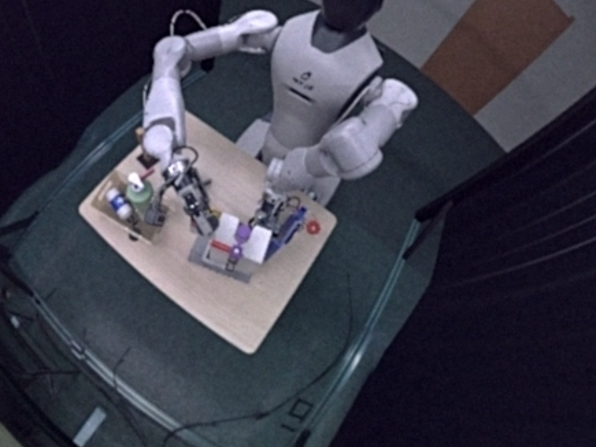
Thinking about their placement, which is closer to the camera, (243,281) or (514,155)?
(243,281)

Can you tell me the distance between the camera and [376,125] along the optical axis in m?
0.548

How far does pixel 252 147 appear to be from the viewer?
1379 millimetres

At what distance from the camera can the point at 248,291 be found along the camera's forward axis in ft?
2.830

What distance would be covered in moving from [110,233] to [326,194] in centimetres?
105.5

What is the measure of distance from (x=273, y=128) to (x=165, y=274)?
0.634 metres

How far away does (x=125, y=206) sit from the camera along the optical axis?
0.764 metres

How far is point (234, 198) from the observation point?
0.954 m

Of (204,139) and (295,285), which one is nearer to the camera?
(295,285)

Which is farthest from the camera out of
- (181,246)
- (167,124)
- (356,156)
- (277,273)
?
(277,273)

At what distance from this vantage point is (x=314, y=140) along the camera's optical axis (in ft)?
3.023

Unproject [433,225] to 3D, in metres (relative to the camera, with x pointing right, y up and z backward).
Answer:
(0.940, -0.021, -1.730)

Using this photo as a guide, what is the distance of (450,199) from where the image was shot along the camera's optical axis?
1658 mm

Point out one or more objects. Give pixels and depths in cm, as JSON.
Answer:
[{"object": "small bottle", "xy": [118, 198], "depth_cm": 75.4}]

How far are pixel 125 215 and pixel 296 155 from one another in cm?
58.5

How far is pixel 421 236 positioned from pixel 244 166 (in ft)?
4.401

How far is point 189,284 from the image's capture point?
809 millimetres

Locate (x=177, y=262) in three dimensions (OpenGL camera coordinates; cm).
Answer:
(-39.0, -13.0, -81.8)
